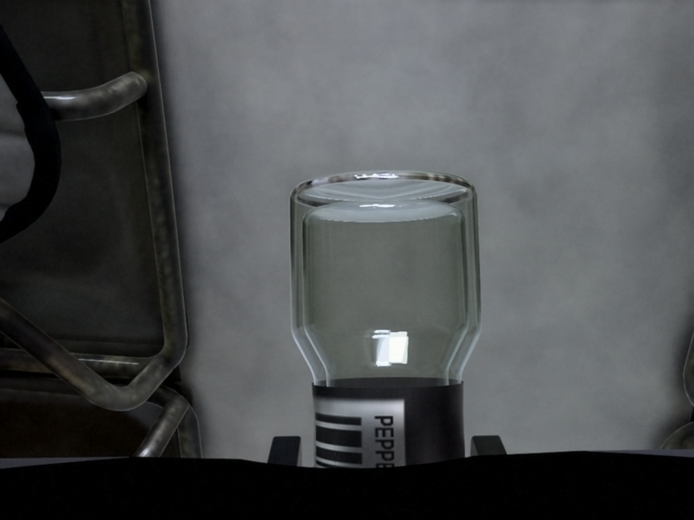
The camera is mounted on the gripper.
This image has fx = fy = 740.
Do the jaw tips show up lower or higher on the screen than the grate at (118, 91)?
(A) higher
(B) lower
B
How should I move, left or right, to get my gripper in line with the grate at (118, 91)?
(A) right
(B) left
B
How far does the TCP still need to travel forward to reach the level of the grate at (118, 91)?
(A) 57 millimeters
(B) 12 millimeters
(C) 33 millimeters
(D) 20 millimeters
C
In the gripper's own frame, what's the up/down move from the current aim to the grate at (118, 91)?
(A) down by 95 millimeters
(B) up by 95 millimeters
B
